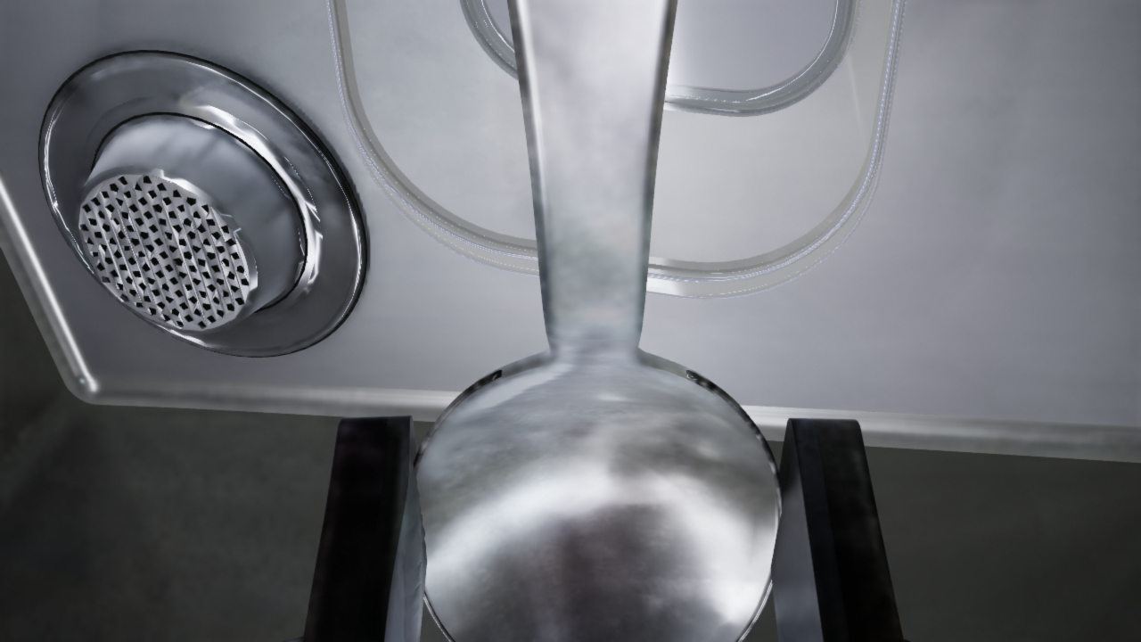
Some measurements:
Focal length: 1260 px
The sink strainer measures 114 mm across.
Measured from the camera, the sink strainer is 390 mm away.
